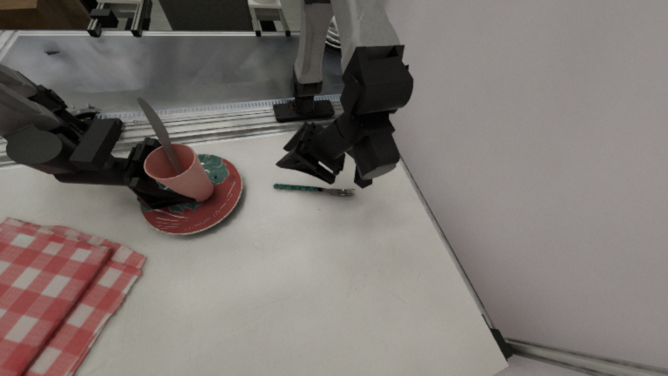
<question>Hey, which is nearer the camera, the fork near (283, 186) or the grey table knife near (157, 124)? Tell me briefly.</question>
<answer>The grey table knife is closer.</answer>
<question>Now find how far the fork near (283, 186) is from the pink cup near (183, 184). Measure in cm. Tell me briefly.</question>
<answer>About 21.5 cm apart.</answer>
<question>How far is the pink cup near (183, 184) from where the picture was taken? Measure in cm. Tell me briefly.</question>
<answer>The camera is 39.6 cm from the pink cup near (183, 184).</answer>
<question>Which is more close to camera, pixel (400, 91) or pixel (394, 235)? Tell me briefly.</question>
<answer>Pixel (400, 91) is nearer the lens.</answer>
